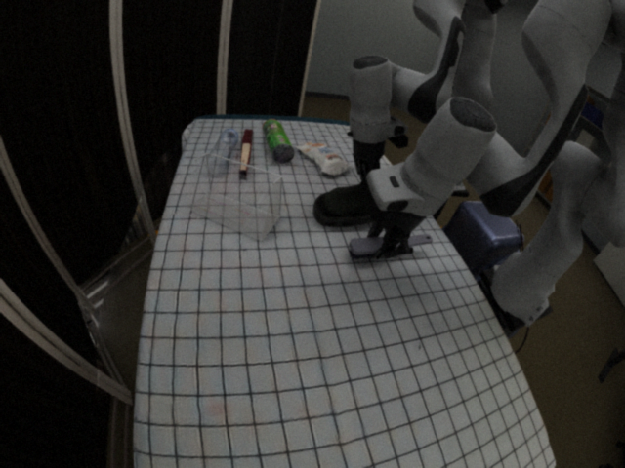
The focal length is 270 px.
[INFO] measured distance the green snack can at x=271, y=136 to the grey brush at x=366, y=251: 48.1 cm
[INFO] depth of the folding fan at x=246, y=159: 74.2 cm
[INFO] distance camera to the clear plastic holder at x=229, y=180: 54.4 cm
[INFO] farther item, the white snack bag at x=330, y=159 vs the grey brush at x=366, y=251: The white snack bag
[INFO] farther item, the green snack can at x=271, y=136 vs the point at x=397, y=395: The green snack can at x=271, y=136
